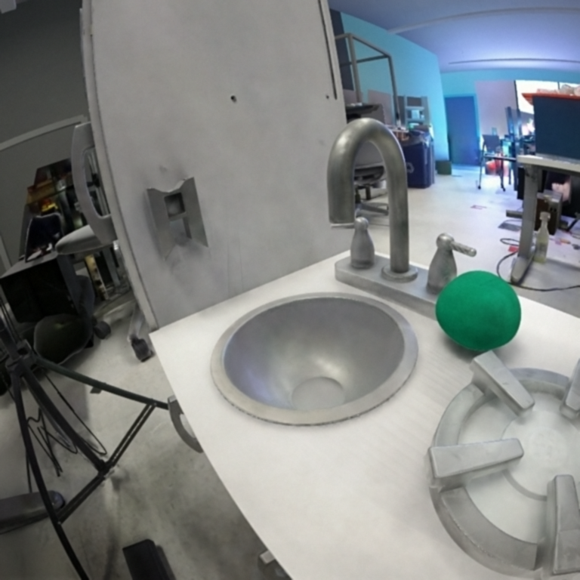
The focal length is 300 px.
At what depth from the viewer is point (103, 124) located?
194mm

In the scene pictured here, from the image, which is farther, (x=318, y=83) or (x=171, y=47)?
(x=318, y=83)

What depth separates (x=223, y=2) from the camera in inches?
7.94

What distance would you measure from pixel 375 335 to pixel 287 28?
0.36m

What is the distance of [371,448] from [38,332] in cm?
133.2

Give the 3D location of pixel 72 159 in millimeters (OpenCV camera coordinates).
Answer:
(-205, -123, 209)

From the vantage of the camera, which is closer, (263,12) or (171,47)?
(171,47)

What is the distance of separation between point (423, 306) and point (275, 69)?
291 mm

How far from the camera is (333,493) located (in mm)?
119

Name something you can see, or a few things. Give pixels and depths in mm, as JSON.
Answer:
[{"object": "bottle", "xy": [538, 255], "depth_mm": 1223}, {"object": "green ball-like toy", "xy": [476, 303], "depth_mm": 159}, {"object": "tap spout", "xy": [390, 153], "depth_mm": 222}, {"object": "faucet handle", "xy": [445, 272], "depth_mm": 228}, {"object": "gray sink bowl", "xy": [320, 368], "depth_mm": 287}]

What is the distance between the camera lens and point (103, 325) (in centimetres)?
115.6

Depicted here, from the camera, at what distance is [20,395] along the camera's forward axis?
326 mm

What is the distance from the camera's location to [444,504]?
9.2 centimetres

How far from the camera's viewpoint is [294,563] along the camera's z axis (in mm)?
88

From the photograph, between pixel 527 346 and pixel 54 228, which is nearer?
pixel 527 346

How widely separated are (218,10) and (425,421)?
1.311ft

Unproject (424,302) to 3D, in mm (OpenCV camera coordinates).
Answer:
(115, 11, 237)

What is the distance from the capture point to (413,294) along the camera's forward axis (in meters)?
0.25
